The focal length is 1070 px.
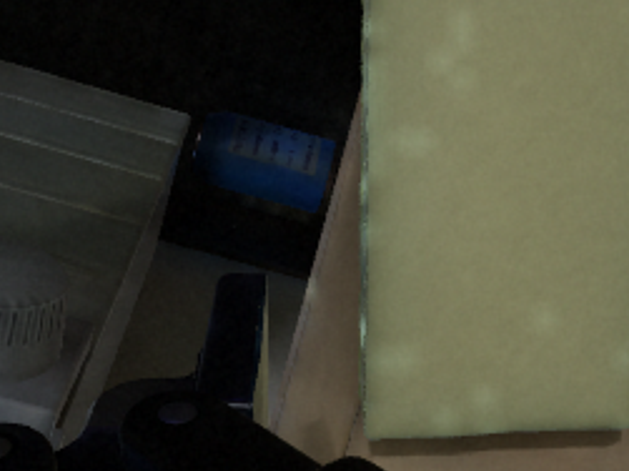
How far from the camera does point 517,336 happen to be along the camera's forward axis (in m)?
0.238

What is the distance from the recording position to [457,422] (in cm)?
24.6

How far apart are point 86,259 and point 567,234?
1.126ft

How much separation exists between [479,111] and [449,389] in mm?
65

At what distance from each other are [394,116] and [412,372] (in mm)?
60

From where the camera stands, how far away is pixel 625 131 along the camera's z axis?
221 mm

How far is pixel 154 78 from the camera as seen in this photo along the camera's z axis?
0.954m

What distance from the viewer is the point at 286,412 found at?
0.891ft

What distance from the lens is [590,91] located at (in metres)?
0.218

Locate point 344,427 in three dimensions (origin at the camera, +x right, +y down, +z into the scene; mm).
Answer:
(8, 49, 273)

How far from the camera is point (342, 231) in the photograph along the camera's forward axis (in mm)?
253

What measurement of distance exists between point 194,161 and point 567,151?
716 mm

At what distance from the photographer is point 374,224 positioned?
227 millimetres

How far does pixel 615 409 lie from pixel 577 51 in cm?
8.6

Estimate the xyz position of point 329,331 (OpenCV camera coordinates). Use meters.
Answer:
(0.004, 0.024, 0.263)

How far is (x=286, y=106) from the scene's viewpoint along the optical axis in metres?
0.960

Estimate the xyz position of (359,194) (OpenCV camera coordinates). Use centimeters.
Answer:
(1.1, -1.0, 24.9)
